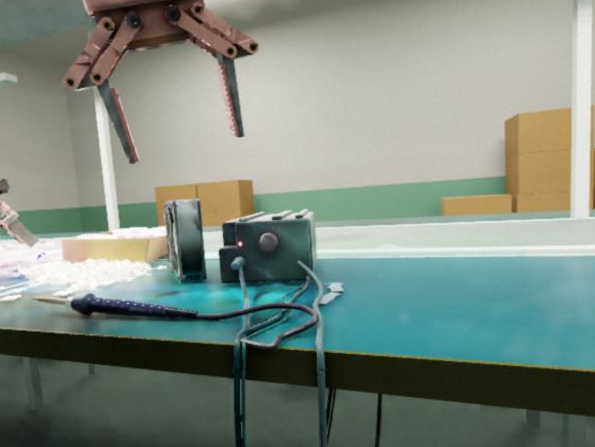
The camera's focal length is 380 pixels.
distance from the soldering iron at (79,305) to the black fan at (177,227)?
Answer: That's roughly 0.17 m.
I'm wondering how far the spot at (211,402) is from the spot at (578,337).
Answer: Just about 1.56 m.
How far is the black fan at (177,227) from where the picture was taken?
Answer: Estimated at 0.52 m.
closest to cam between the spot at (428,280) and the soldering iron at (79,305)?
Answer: That's the soldering iron at (79,305).
